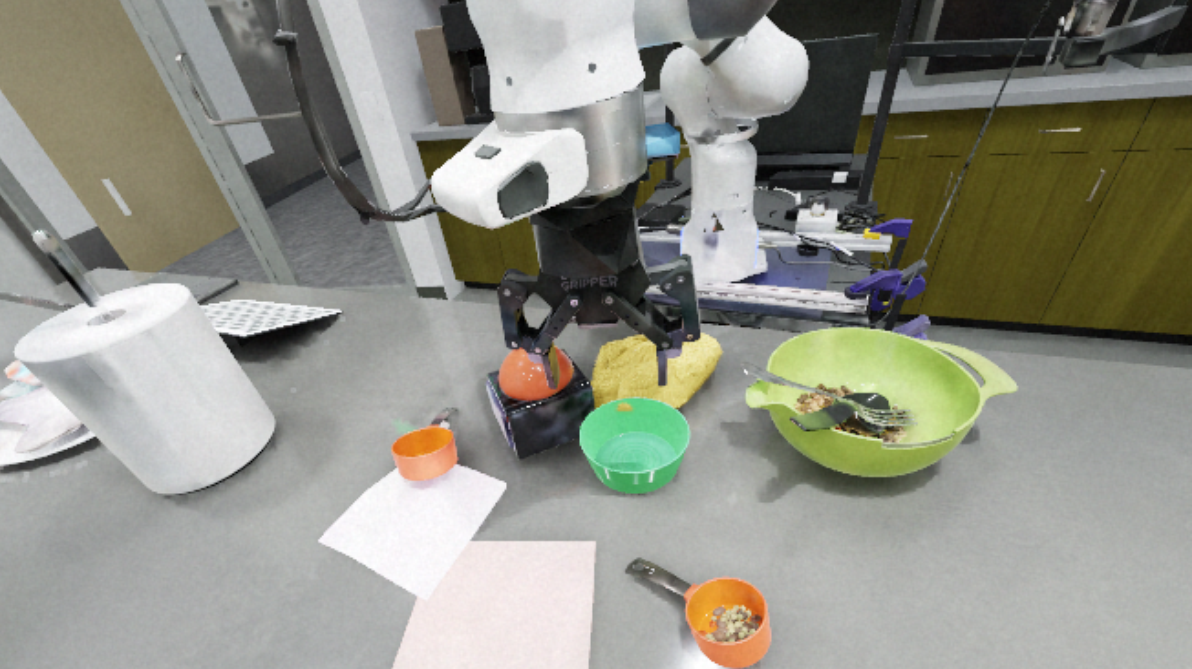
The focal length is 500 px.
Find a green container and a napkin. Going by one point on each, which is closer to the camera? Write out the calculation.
Green container: at (613, 443), depth ≈ 60.2 cm
Napkin: at (485, 637), depth ≈ 44.0 cm
Depths: 44.0 < 60.2
Closer: napkin
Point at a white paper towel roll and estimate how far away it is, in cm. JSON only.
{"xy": [117, 390], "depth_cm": 53.6}
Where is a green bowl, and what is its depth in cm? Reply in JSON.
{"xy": [942, 399], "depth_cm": 52.3}
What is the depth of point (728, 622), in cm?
40.9
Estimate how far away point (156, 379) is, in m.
0.552
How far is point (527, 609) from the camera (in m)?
0.454
